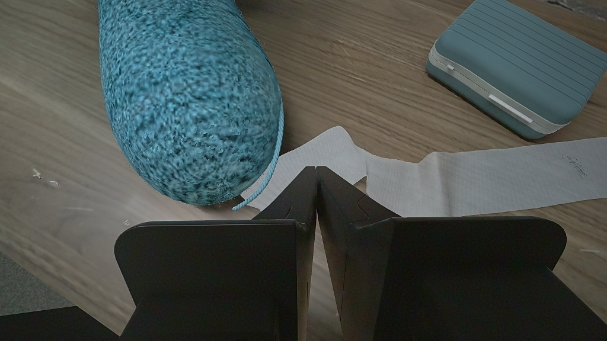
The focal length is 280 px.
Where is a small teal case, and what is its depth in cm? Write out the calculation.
Position in the image: (483, 46)
Opposite edges: (450, 24), (583, 106)
Size in pixels = √((583 - 450)² + (106 - 24)²) = 156 px
Actual size ≈ 11.2 cm
Distance = focal length × actual size / size in pixels = 280 × 11.2 / 156 = 20.1 cm
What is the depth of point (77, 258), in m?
0.201
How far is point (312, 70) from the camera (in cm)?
26.2
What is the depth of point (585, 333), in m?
0.036
